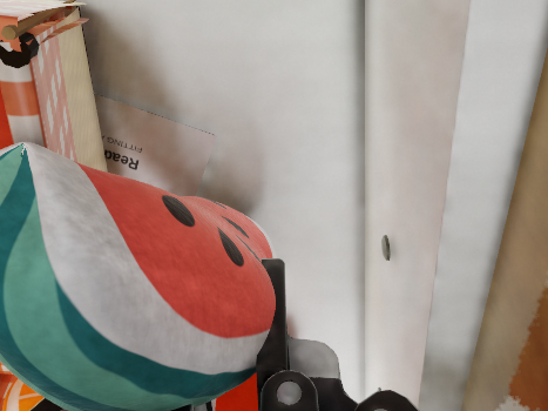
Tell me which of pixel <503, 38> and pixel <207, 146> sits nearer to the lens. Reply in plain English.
pixel <503, 38>
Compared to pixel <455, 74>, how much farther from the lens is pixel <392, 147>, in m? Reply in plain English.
Around 0.056 m, I think.
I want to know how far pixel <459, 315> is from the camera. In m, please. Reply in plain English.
Roughly 0.105 m from the viewpoint.
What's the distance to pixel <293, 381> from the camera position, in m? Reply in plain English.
It's roughly 0.094 m from the lens.
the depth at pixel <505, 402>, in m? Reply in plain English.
0.097 m or so.
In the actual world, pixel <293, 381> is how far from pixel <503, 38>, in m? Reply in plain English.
Roughly 0.073 m in a straight line.
